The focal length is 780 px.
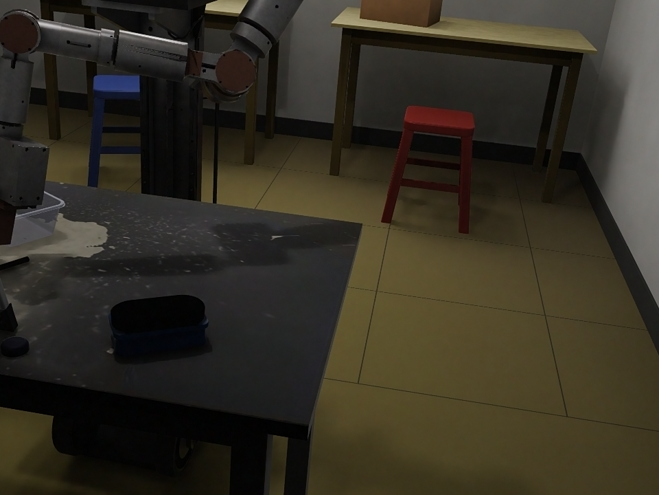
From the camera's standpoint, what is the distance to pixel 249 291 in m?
1.155

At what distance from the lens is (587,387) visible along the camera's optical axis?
2.370m

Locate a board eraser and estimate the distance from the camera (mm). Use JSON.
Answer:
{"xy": [187, 320], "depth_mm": 980}

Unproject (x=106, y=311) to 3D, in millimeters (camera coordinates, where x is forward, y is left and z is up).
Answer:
(1067, 308, -88)

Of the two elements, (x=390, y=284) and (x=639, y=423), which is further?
(x=390, y=284)

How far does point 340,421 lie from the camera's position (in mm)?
2112

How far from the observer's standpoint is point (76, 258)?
1.204 metres

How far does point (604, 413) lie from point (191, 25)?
1.561 meters

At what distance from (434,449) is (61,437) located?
0.933 metres

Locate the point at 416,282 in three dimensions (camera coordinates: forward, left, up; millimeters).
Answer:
(2913, -324, -132)

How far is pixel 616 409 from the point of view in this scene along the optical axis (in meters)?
2.277

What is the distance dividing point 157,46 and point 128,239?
0.335 metres

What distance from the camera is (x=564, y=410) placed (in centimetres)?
224.8

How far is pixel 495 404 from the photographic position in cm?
224.6

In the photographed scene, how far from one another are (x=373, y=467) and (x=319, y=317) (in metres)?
0.970

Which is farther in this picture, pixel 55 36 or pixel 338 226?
pixel 338 226

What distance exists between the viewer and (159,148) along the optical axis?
73.14 inches
